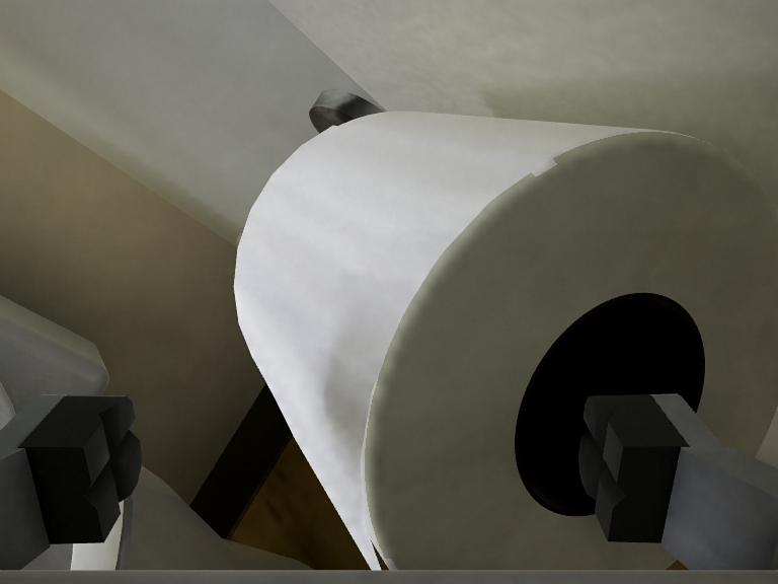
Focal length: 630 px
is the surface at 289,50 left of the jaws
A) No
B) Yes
B

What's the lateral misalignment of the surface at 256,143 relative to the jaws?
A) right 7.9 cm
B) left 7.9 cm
B

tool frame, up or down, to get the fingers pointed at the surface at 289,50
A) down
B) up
B

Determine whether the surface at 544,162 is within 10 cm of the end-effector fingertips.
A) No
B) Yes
B

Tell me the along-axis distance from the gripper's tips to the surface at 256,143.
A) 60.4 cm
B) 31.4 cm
B

